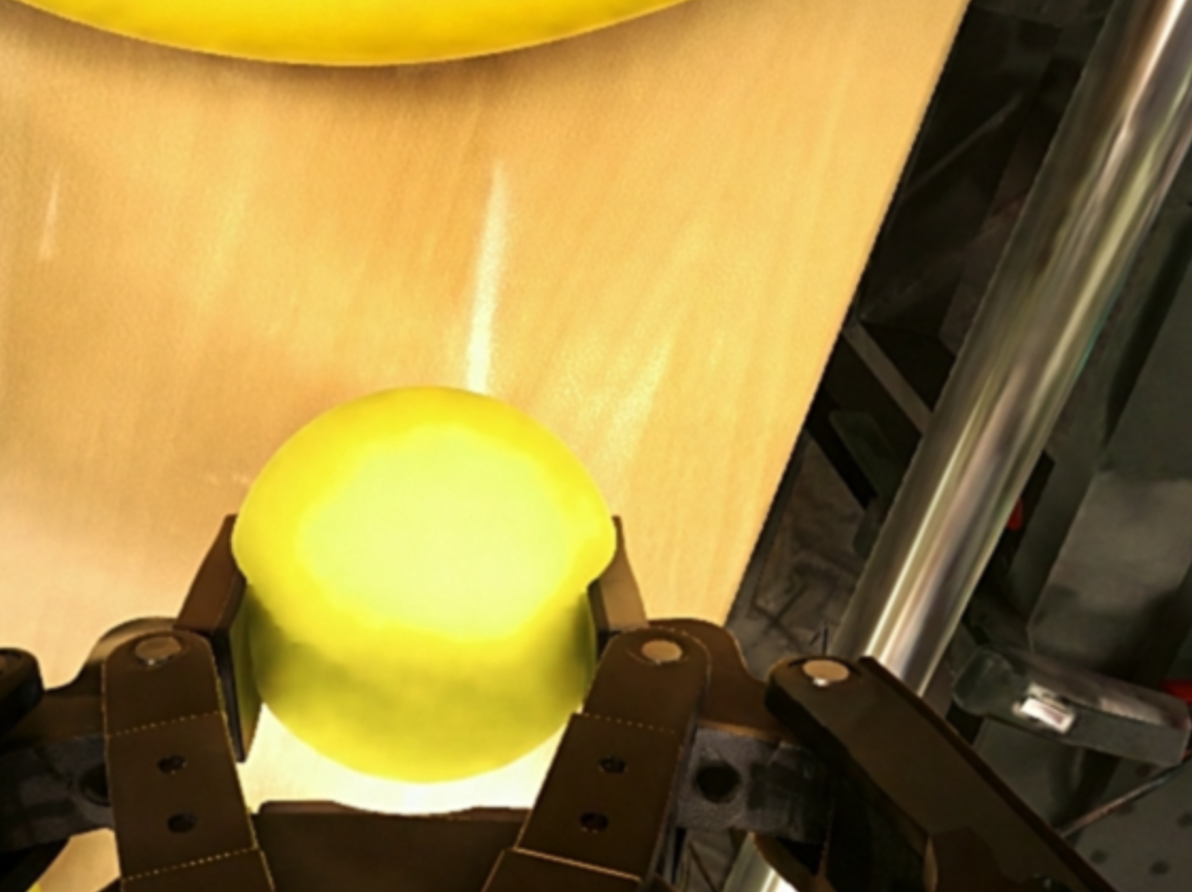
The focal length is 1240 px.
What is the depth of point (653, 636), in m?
0.156
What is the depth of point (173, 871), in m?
0.108
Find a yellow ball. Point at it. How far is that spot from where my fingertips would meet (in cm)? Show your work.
Where the fingertips would meet: pixel (429, 551), depth ≈ 19.9 cm
Yellow ball: pixel (426, 534), depth ≈ 16.0 cm
Forward = object depth - fingertip depth = 16.0 - 19.9 = -3.9 cm
Right of the fingertips ≈ 0.1 cm
Down from the fingertips ≈ -0.4 cm
Distance = sqrt(forward^2 + right^2 + down^2) = sqrt((-3.9)^2 + 0.1^2 + (-0.4)^2) = 3.9 cm
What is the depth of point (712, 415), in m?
0.251
